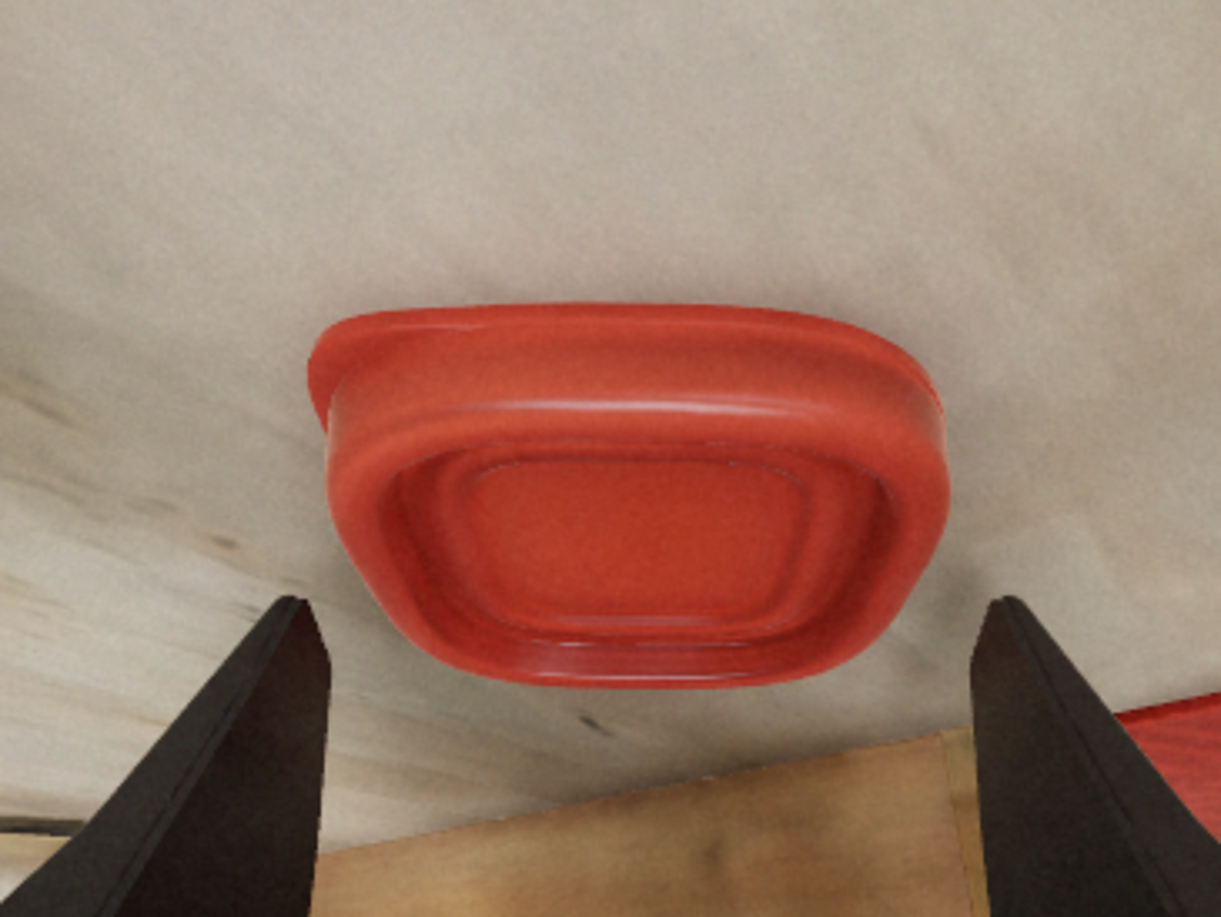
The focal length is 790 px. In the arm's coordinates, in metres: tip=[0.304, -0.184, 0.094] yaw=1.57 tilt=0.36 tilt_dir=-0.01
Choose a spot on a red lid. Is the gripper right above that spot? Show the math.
Red lid: pixel (486, 480)
Spot straight below the gripper: (651, 542)
Offset right in the picture ≈ -0.017 m
Offset up in the picture ≈ 0.013 m
Picture right, in the arm's axes = (cos(yaw), sin(yaw)) = (cos(1.57), sin(1.57)) = (0.001, 1.000)
Picture up, in the arm's axes = (-sin(yaw), cos(yaw)) = (-1.000, 0.001)
Move = offset right × picture right + offset up × picture up = -0.017 × (0.001, 1.000) + 0.013 × (-1.000, 0.001) = (-0.013, -0.017) m
New position = tip + move = (0.304, -0.184) + (-0.013, -0.017) = (0.291, -0.201) m
Distance to move = √((-0.013)² + (-0.017)²) = 0.021 m
Lined up (within 0.02 m)? 0.021 ≥ 0.02, so no
